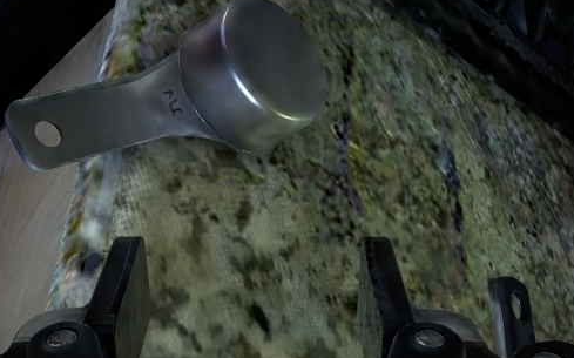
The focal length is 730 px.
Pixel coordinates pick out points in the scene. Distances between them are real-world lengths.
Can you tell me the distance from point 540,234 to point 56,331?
0.355m

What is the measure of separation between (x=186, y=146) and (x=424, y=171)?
147 millimetres

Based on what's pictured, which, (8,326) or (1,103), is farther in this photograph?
(1,103)

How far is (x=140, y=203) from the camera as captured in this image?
240mm

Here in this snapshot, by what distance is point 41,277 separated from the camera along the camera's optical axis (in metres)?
0.287

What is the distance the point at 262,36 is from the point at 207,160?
0.050m

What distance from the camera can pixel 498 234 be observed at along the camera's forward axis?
0.393 m

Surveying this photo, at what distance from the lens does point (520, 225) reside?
413mm

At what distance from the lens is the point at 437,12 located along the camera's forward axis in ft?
1.357

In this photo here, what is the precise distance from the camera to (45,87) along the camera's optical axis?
0.390 meters

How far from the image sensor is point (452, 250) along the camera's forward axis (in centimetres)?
35.7

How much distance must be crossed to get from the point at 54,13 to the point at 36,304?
0.210 meters

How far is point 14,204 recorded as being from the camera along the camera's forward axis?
1.154ft

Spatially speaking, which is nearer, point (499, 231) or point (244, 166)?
point (244, 166)

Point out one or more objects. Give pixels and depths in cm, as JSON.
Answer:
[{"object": "small silver measuring cup", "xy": [258, 94], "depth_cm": 25.6}, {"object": "black stove", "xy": [540, 73], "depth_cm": 45.7}]

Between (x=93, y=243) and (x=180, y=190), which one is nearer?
(x=93, y=243)

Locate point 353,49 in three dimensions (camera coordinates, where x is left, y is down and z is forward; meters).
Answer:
(-0.033, -0.064, 0.360)

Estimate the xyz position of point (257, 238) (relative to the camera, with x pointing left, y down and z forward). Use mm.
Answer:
(11, 22, 270)
